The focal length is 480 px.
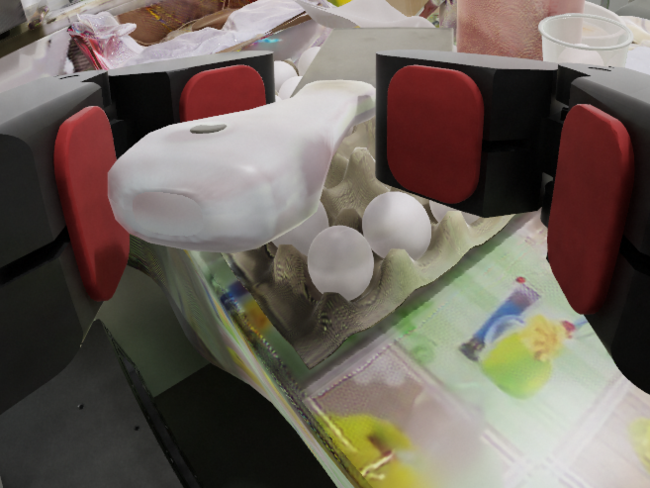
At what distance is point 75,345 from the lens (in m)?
0.074

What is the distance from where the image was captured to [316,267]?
0.273 metres

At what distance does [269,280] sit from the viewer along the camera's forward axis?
0.972ft

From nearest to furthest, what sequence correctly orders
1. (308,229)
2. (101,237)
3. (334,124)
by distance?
(101,237) < (334,124) < (308,229)

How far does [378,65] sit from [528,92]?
44mm

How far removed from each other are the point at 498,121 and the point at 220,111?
0.235ft

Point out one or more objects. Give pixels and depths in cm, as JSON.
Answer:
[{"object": "white handled spatula", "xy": [218, 210], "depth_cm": 6.3}, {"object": "egg", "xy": [333, 256], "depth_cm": 26.6}]

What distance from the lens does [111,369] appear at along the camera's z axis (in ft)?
2.483

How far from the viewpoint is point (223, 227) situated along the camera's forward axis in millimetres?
64

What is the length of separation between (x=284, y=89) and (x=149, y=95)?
1.079 feet

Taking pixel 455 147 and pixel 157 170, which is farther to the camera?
pixel 455 147

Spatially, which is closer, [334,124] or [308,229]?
[334,124]

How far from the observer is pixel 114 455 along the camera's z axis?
2.111 feet

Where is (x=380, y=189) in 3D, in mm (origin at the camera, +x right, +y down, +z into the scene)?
(41, -40, 351)

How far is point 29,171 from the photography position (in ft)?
0.198

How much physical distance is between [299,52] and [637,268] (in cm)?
53.6

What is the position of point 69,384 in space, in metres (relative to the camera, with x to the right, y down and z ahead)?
(-0.450, 0.253, 0.739)

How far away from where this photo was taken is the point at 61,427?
680 millimetres
